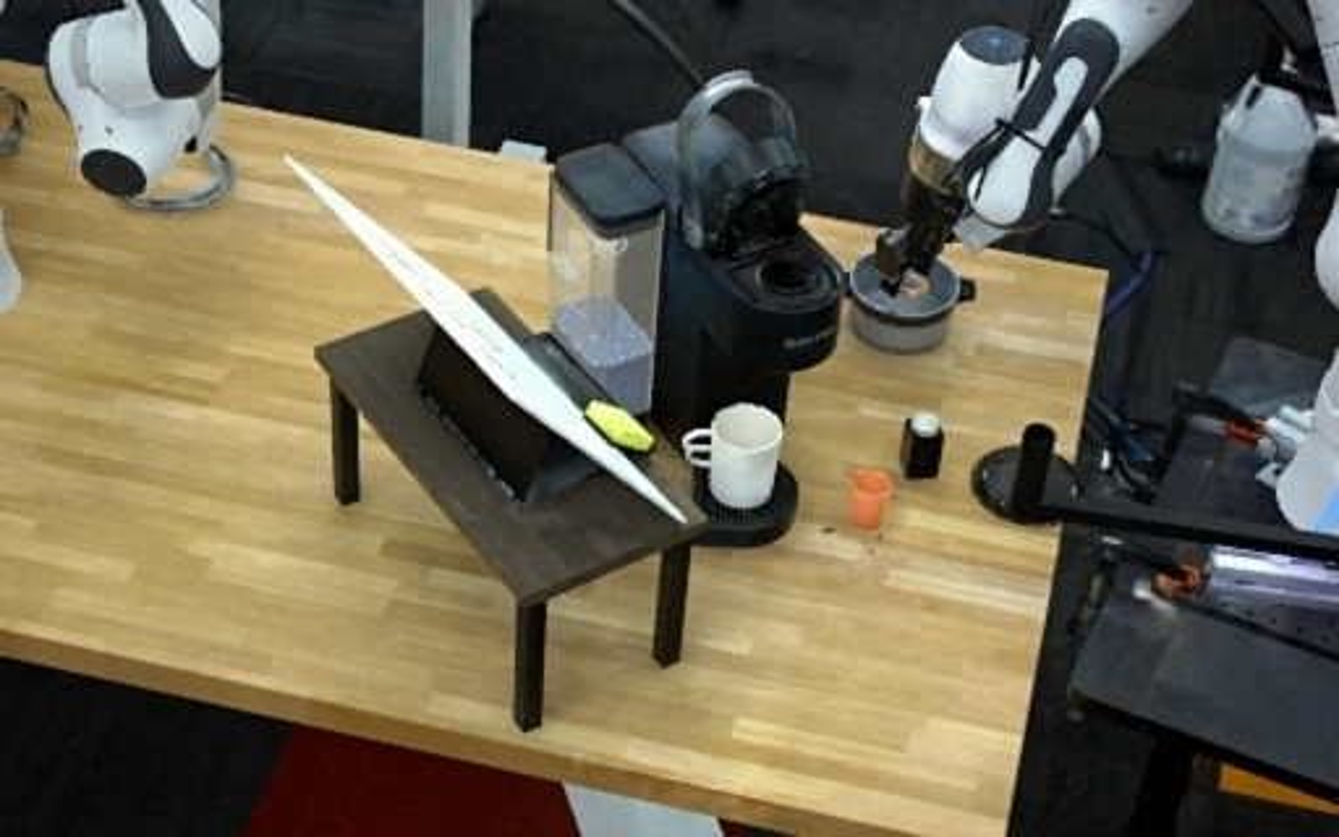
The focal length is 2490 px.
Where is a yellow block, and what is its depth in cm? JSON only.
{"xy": [631, 438], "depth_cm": 231.7}
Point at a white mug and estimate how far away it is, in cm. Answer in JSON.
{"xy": [744, 464], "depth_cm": 250.8}
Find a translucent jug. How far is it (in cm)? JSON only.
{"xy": [1261, 187], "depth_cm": 420.0}
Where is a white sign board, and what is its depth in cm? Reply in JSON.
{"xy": [516, 440], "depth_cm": 228.9}
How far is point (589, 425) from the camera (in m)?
2.326
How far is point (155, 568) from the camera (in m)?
2.481
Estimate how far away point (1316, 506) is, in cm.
239.6
